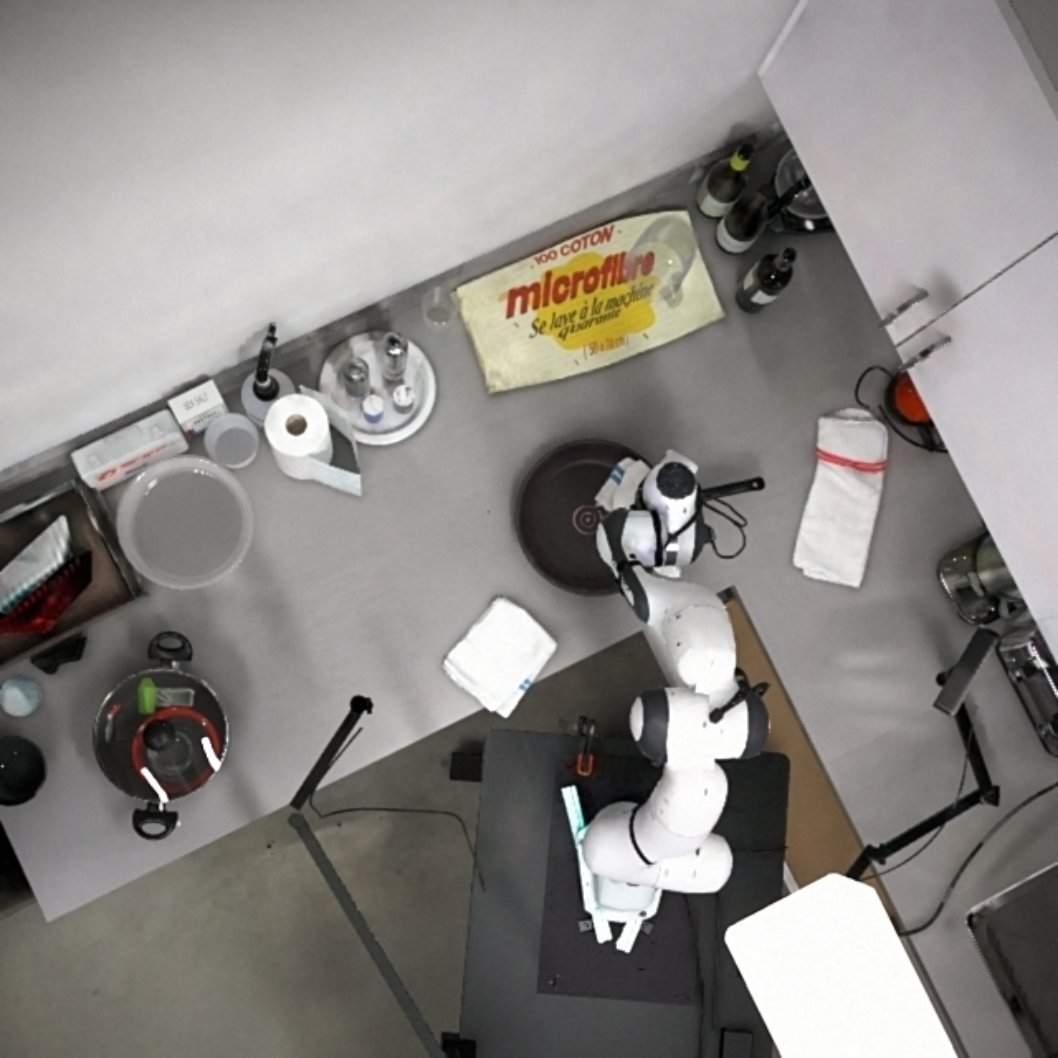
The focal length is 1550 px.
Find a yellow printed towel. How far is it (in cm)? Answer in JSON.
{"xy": [567, 333], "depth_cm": 315.2}
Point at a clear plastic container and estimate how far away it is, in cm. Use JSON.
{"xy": [187, 518], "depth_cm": 302.1}
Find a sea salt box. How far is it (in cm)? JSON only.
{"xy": [195, 424], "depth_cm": 296.0}
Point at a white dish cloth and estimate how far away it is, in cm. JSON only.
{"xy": [476, 660], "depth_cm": 304.5}
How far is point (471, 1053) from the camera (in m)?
2.917
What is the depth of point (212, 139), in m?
1.905
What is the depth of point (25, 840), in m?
2.943
